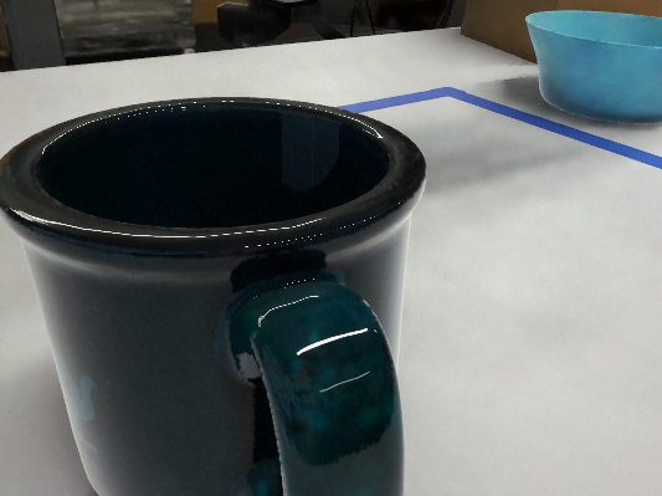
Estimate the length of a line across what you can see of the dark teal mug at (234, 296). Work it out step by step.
True size ≈ 8.3 cm
Endpoints: (37, 296), (403, 296)
Apparent size = 403 − 37 = 366 px
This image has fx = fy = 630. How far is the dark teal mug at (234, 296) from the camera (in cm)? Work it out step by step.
Distance from the camera = focal length × true size / apparent size = 630 × 8.3 / 366 = 14.3 cm
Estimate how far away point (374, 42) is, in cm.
77.0
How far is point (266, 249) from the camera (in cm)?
12.0
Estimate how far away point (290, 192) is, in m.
0.210
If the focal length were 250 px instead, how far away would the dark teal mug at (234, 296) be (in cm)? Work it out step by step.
Distance from the camera = focal length × true size / apparent size = 250 × 8.3 / 366 = 5.7 cm
